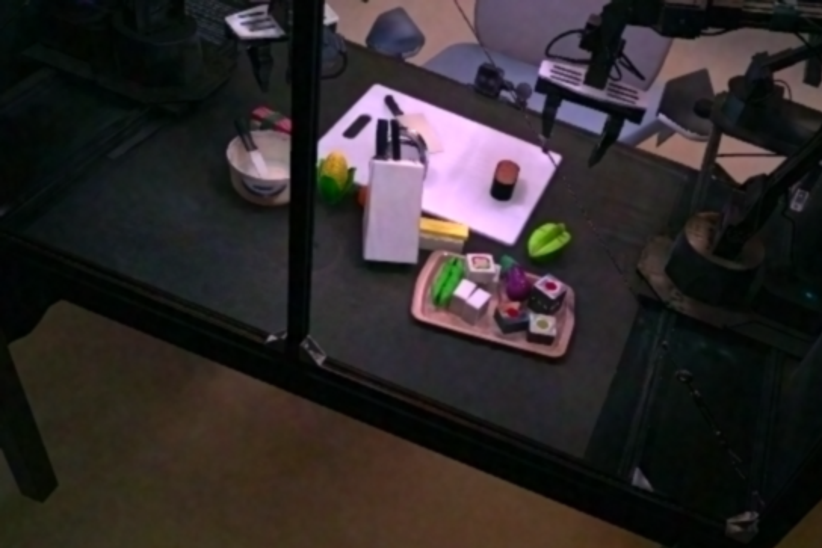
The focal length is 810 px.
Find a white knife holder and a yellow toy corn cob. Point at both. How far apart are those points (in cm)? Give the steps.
White knife holder: pixel (395, 207), depth ≈ 110.4 cm
Yellow toy corn cob: pixel (330, 197), depth ≈ 119.9 cm
Difference in the image plane ≈ 11.2 cm
Depth difference = 119.9 − 110.4 = 9.5 cm
Distance = √(difference in the image plane² + depth difference²) = √(11.2² + 9.5²) = 14.7 cm
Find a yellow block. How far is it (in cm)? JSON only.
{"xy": [434, 228], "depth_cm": 117.4}
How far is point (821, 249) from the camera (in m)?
1.283
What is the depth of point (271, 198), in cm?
116.3
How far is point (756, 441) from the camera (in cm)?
107.0
